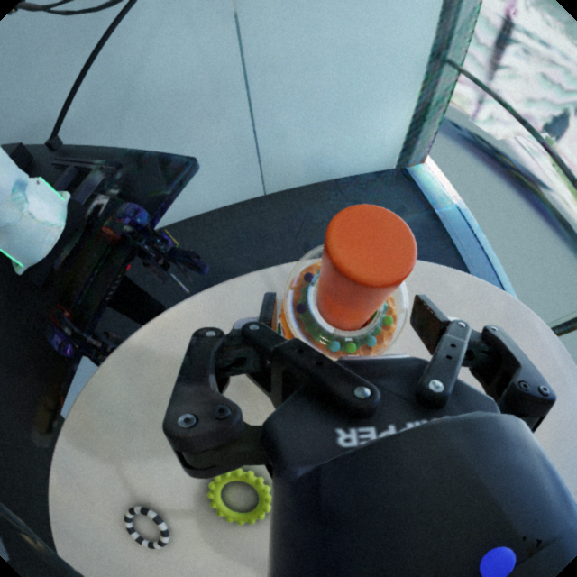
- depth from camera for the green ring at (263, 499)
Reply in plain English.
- Looking through the camera, the green ring at (263, 499) is about 21.2 cm away.
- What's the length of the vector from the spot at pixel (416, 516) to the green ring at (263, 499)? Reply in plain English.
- The distance of the spot at pixel (416, 516) from the green ring at (263, 499) is about 26.1 cm.
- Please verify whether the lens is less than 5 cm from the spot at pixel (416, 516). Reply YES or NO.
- YES.
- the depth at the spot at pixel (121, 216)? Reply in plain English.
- The distance from the camera to the spot at pixel (121, 216) is 39.6 cm.
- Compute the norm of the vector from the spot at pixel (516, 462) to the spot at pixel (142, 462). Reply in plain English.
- As the crow flies, the spot at pixel (516, 462) to the spot at pixel (142, 462) is 33.7 cm.
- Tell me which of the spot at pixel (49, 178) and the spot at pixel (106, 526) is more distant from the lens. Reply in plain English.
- When the spot at pixel (49, 178) and the spot at pixel (106, 526) are compared by camera distance, the farther is the spot at pixel (49, 178).
